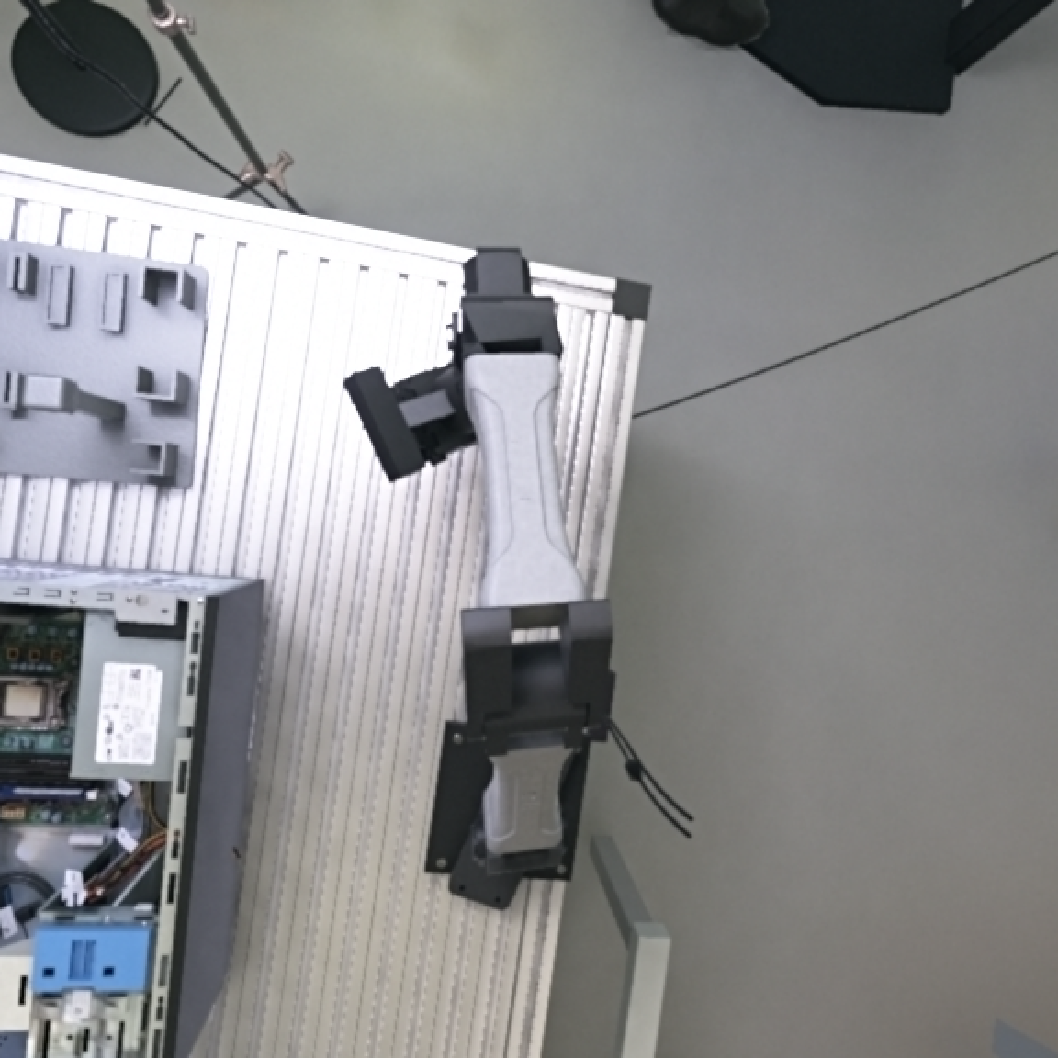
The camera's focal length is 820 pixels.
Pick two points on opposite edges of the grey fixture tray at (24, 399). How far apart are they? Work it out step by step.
Actual size ≈ 22.2 cm
Edge pixels: (64, 477), (84, 248)
Apparent size = √((84 − 64)² + (477 − 248)²) = 230 px
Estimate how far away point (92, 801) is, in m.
0.790
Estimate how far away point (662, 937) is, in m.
1.305
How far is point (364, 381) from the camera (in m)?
0.645
